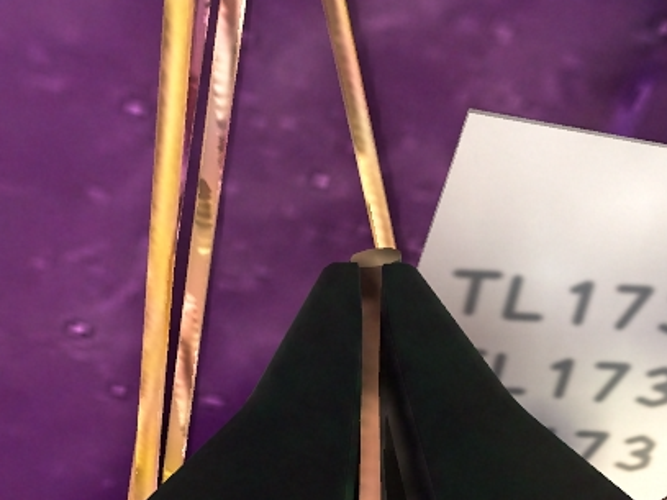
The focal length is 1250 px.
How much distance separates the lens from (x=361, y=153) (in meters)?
0.221

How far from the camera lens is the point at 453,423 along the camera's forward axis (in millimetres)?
84

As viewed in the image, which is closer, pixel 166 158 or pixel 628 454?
pixel 166 158

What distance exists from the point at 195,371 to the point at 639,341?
0.090 m

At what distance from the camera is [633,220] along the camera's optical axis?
23.3 cm

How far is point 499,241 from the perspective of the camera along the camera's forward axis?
236 millimetres

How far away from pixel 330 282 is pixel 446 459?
0.036 m

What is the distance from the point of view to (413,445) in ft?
0.283

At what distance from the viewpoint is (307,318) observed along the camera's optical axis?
10.3cm

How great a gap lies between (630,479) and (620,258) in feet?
0.206

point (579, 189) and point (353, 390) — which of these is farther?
point (579, 189)

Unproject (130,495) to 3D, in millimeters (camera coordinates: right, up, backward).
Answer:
(-45, -55, -279)

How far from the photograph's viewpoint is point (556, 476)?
0.076m

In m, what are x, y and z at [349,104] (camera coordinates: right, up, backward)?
(0.003, 0.025, -0.215)

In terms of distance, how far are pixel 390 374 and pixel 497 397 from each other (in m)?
0.016

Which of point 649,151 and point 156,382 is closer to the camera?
point 649,151

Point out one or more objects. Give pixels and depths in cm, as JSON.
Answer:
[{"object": "thin bamboo stick", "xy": [145, 479], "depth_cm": 27.1}]

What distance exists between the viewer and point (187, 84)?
21.3 cm
